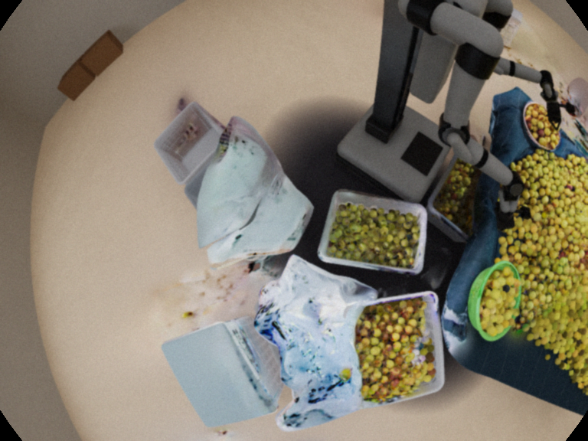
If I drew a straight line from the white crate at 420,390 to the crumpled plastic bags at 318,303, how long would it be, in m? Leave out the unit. 0.573
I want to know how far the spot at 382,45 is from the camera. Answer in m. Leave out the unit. 0.593
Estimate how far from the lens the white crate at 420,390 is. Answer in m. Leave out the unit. 0.690
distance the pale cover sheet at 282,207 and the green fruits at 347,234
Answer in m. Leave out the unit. 0.294
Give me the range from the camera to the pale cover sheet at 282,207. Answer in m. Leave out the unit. 0.961
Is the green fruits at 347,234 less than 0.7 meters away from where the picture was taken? No.
